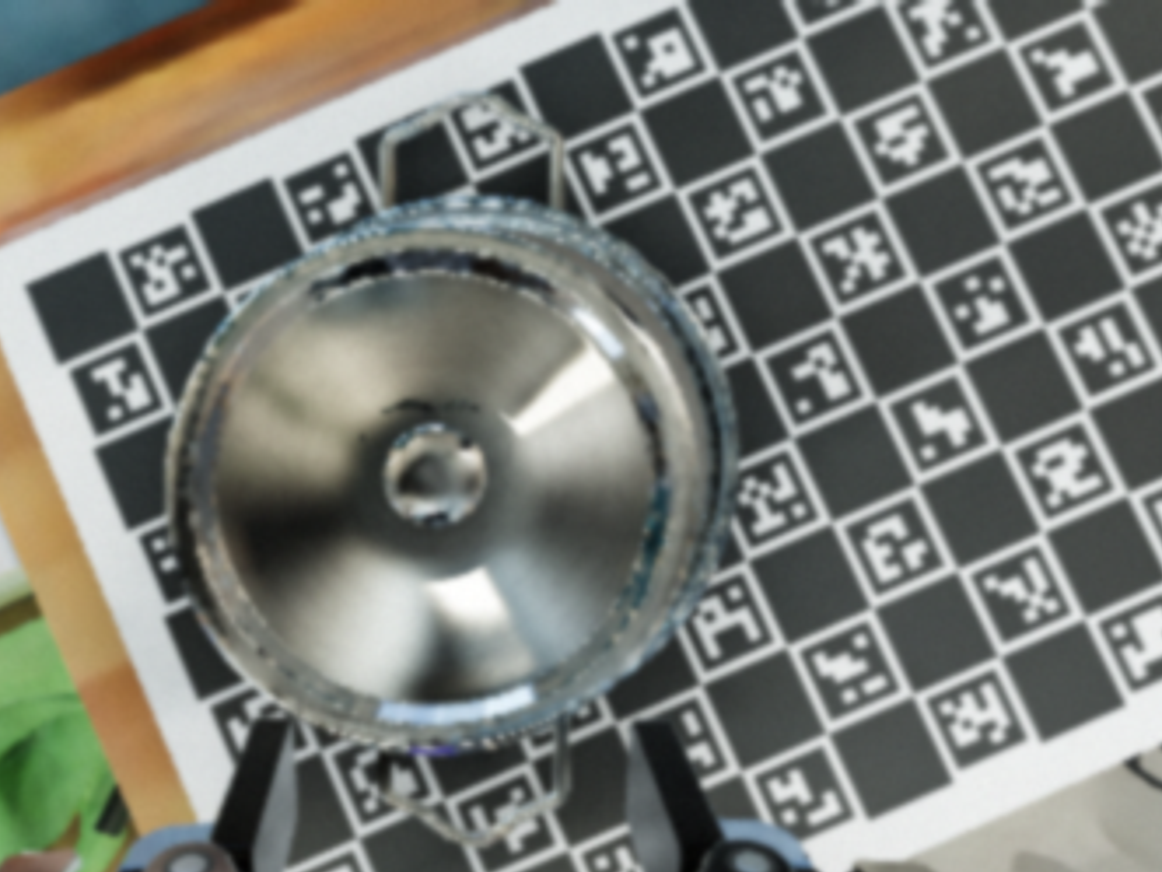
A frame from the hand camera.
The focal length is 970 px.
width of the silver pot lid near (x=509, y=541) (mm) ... 97
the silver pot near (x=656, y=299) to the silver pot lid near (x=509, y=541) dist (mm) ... 54
